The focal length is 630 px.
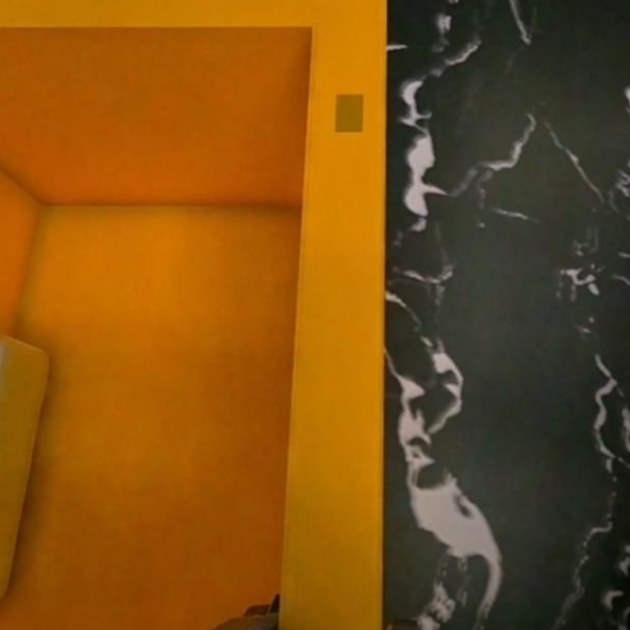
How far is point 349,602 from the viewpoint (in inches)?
3.49

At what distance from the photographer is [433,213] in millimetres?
195

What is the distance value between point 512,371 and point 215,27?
11.8 centimetres

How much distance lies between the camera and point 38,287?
19.5 centimetres

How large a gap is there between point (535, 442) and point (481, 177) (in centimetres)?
8.5

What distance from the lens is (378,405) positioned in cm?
9.6

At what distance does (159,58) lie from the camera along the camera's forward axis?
0.13m

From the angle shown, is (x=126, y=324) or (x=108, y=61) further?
(x=126, y=324)

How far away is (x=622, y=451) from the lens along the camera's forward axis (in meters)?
0.17

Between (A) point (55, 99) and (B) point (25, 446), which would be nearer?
(A) point (55, 99)

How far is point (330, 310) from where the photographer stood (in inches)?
4.00

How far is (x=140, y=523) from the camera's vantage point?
0.17 m

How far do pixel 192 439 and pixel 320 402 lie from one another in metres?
0.09

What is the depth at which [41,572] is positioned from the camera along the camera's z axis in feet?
0.56

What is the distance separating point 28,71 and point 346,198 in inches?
3.15

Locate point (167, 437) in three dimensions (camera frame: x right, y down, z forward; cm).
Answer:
(-3.9, 3.3, 17.6)

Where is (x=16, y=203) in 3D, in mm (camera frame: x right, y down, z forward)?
(-84, -32, 190)

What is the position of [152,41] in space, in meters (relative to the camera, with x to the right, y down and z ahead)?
(-0.032, -0.055, 0.128)

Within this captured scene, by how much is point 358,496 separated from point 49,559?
0.11 m

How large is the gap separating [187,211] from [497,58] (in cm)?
11.9

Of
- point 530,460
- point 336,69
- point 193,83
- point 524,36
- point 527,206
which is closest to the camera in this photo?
point 336,69

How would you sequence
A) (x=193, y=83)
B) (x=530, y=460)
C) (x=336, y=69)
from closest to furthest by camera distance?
1. (x=336, y=69)
2. (x=193, y=83)
3. (x=530, y=460)
